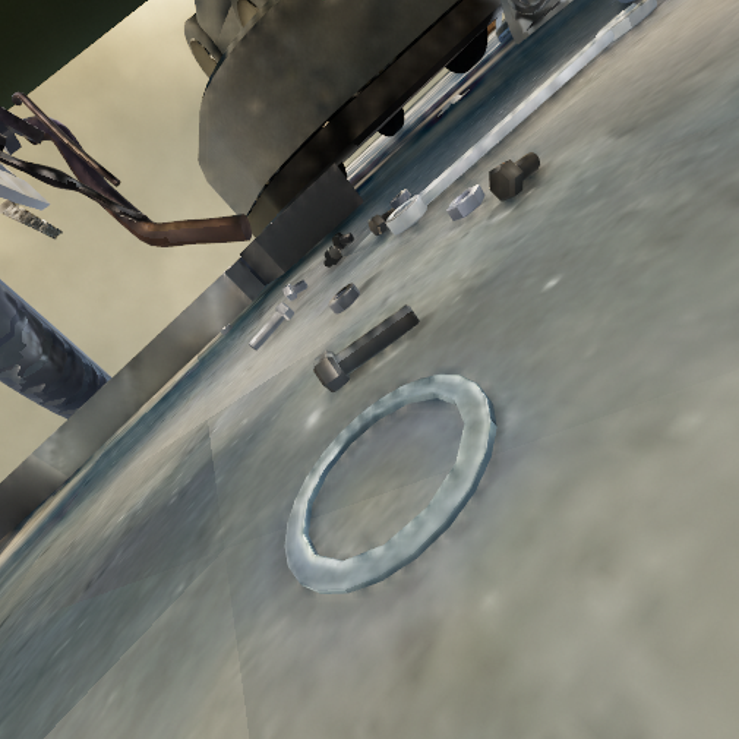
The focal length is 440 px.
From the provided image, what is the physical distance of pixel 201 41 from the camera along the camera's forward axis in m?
1.024

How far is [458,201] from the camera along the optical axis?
160 millimetres

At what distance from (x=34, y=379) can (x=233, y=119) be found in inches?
18.58

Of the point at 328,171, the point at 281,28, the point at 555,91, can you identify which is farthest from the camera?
the point at 281,28

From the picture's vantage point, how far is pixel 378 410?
83 mm

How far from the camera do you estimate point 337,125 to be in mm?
701

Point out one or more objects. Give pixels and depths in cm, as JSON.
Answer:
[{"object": "pale ring gasket", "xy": [338, 575], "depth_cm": 5.5}, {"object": "motorcycle", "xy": [29, 360], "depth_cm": 56.9}, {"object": "silver combination spanner", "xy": [409, 208], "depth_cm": 20.4}, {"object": "loose bolt", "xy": [369, 346], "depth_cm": 10.9}]

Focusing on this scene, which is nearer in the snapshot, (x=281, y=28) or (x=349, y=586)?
(x=349, y=586)

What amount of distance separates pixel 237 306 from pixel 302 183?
332 millimetres

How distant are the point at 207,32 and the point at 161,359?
869mm

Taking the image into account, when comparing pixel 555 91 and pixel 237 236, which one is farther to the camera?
pixel 237 236

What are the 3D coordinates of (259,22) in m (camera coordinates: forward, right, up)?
(0.666, -0.150, 0.477)

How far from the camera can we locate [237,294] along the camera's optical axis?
500 millimetres

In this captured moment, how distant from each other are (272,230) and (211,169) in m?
0.592

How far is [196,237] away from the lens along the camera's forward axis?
0.492 m

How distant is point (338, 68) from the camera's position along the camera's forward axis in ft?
2.275

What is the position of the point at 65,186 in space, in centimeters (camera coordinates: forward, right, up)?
(46.8, -29.8, 17.6)

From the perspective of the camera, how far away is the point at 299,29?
0.669 m
